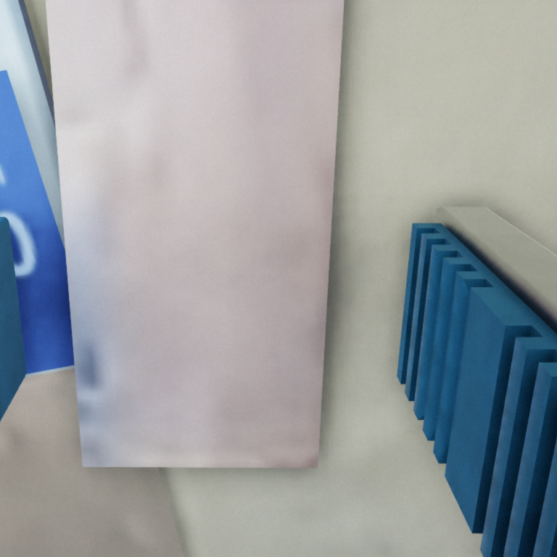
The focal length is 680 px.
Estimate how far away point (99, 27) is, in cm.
7.5
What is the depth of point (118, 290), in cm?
8.5
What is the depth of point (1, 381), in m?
0.078
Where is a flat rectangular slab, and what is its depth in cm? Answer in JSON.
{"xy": [157, 181], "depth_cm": 8.0}
